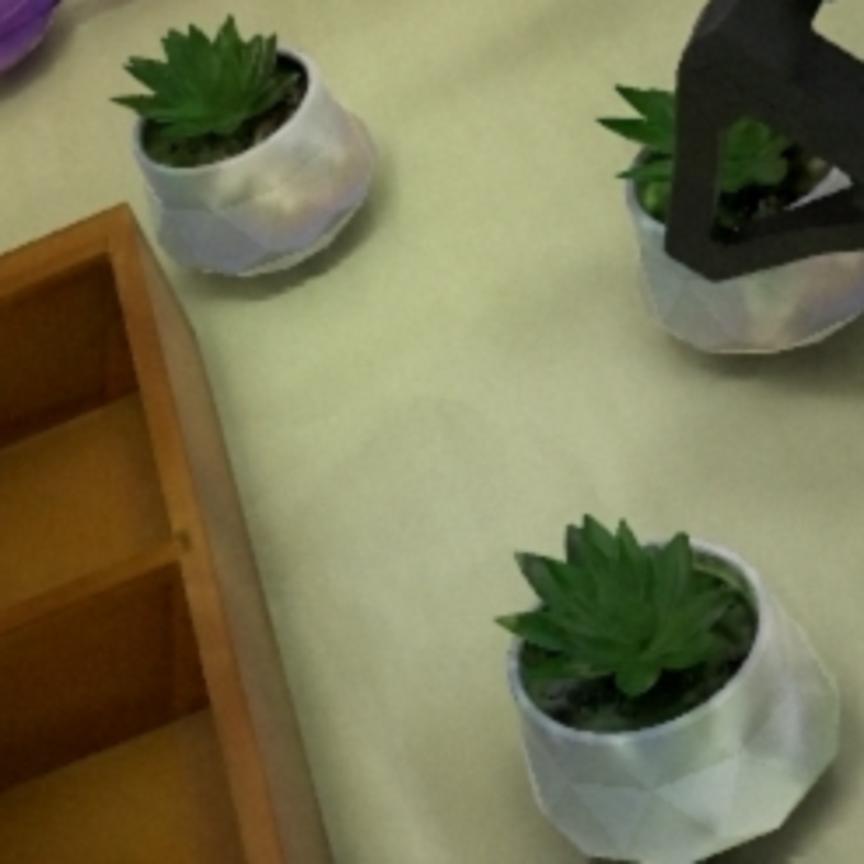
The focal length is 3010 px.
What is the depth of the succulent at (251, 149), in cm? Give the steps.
True size ~ 6.7 cm
Endpoints: (214, 38), (290, 265)
Apparent size = sqrt((290 - 214)**2 + (265 - 38)**2) = 239 px
Depth = focal length * true size / apparent size = 3010 * 6.7 / 239 = 84.4 cm
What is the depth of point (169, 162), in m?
0.823
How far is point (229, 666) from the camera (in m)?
0.640
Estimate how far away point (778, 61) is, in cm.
59.7
